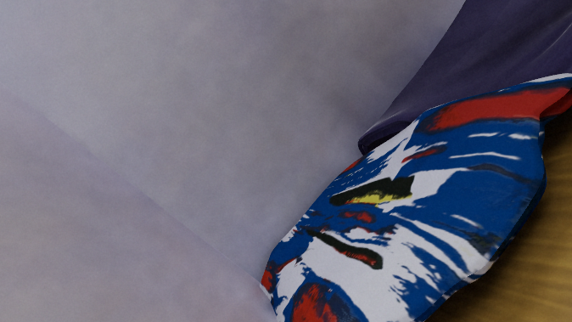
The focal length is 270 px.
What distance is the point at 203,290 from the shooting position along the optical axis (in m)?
0.19

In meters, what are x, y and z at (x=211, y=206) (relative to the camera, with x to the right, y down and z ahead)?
(-0.113, 0.069, 0.373)

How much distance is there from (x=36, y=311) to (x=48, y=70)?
42.5 cm

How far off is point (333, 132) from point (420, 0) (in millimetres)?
277

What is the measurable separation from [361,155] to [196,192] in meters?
0.26

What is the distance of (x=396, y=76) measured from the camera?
487 millimetres

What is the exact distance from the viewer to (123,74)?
14.97 inches

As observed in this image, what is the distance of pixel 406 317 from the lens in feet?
0.40

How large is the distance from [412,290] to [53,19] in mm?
540

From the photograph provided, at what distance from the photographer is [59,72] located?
1.174ft

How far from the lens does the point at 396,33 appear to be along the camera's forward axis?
0.50 meters

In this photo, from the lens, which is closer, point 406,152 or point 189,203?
point 406,152

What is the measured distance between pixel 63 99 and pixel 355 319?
0.45 metres

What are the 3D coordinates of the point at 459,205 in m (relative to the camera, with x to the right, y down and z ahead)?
(0.088, 0.025, 0.157)

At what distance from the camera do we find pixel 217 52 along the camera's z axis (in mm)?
423

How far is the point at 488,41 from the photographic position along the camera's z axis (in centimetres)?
31.1

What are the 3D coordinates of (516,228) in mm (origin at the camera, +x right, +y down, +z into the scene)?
(103, 33, 139)

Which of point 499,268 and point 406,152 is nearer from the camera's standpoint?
point 499,268

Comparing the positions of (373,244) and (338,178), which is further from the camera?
(338,178)

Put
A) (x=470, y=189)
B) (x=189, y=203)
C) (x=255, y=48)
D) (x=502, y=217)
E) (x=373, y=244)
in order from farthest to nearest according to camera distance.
(x=255, y=48)
(x=189, y=203)
(x=373, y=244)
(x=470, y=189)
(x=502, y=217)

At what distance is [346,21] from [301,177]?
0.27 meters

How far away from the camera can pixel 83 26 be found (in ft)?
1.25

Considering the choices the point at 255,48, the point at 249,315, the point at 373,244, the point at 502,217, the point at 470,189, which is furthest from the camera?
the point at 255,48
